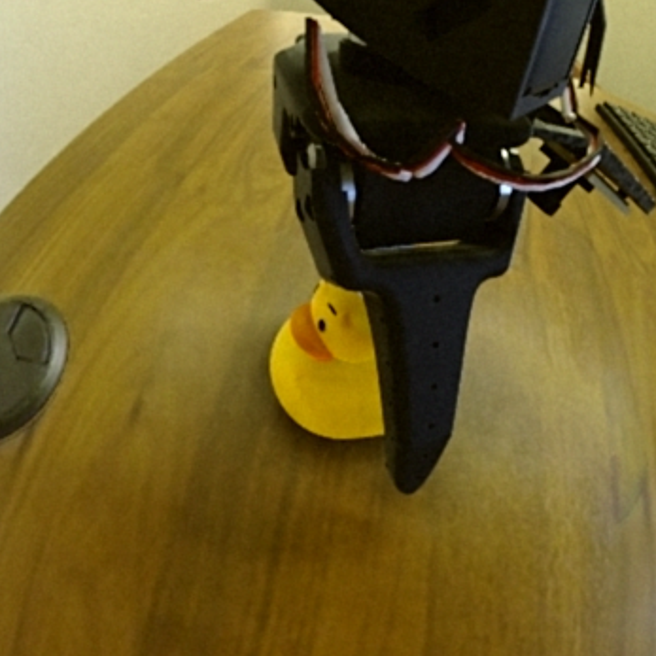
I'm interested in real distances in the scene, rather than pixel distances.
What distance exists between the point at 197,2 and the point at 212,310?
4.499ft

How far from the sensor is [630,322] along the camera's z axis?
0.19m

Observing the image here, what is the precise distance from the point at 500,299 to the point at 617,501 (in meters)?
0.10

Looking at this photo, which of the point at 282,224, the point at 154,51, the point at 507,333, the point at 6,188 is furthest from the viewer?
the point at 154,51

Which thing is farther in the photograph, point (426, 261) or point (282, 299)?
point (282, 299)

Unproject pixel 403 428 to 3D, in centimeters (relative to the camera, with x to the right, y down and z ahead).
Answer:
(1.7, 2.2, 9.7)

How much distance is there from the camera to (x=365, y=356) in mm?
118

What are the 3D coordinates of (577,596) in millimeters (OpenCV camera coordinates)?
(83, 90, 113)

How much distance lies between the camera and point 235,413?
14.6 cm

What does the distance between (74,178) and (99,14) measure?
2.744ft

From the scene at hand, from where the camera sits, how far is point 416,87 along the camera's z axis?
0.263ft

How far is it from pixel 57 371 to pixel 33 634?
94 millimetres

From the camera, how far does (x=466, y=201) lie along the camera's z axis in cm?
8.4

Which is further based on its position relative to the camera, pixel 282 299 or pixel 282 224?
pixel 282 224

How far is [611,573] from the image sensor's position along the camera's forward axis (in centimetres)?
11.7

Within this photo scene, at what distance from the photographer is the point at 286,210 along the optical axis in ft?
0.69

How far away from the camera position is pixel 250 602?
0.360ft

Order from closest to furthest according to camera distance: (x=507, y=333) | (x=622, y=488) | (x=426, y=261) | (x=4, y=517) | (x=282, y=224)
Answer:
1. (x=426, y=261)
2. (x=4, y=517)
3. (x=622, y=488)
4. (x=507, y=333)
5. (x=282, y=224)

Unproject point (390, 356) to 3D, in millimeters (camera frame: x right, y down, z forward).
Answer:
(13, 6, 93)

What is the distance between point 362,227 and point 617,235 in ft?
0.77

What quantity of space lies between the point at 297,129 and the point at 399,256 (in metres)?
0.03

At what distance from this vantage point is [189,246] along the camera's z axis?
19.1 cm

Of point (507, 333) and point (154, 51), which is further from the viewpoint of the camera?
point (154, 51)
